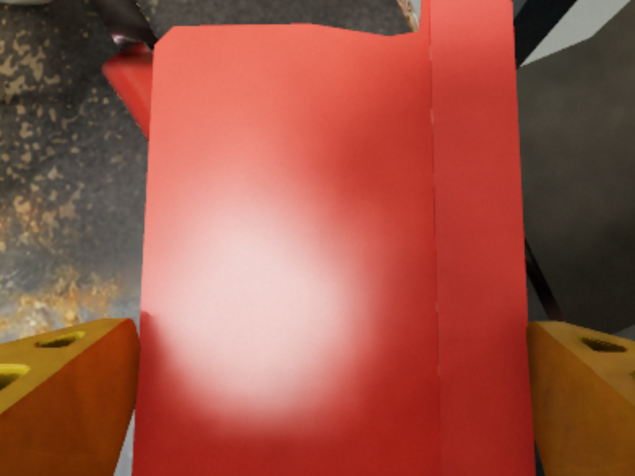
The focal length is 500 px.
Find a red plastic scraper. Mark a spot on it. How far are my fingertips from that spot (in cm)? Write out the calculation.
Where the fingertips would meet: at (328, 344), depth: about 9.4 cm
Red plastic scraper: at (323, 449), depth: about 9.1 cm
Ahead = object depth - fingertip depth = 9.1 - 9.4 = -0.3 cm
Right of the fingertips: about -0.1 cm
Down from the fingertips: about 1.8 cm
Straight-line distance = sqrt(ahead^2 + right^2 + down^2) = sqrt((-0.3)^2 + (-0.1)^2 + 1.8^2) = 1.8 cm
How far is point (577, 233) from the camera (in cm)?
111.5
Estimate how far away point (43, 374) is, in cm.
6.8
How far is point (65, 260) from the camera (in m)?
0.25
